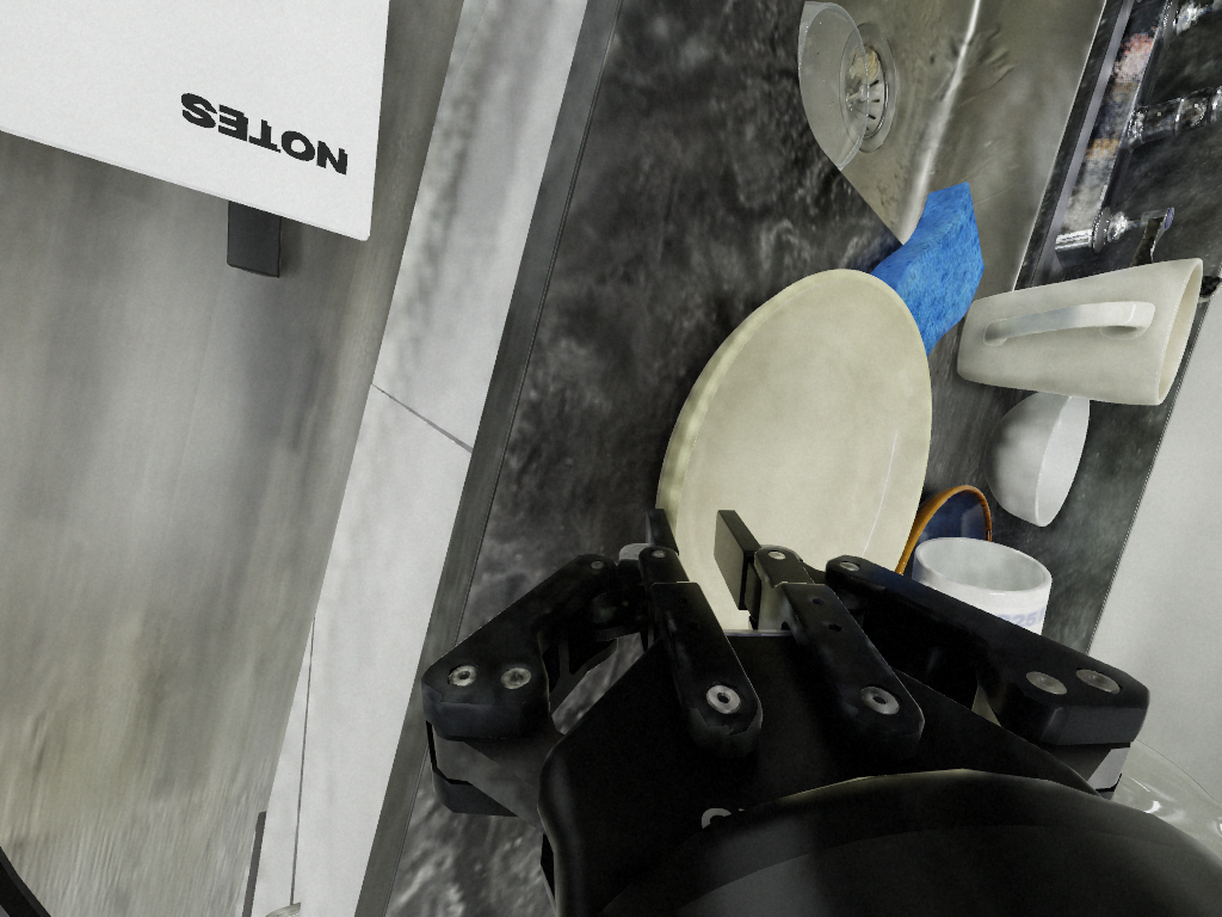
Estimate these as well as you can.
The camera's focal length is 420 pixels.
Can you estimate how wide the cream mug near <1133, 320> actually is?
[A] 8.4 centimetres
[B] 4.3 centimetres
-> A
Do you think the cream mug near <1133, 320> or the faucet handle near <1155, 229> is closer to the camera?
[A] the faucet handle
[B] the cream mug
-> B
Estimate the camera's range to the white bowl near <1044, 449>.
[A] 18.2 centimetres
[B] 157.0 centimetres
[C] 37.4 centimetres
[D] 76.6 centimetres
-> C
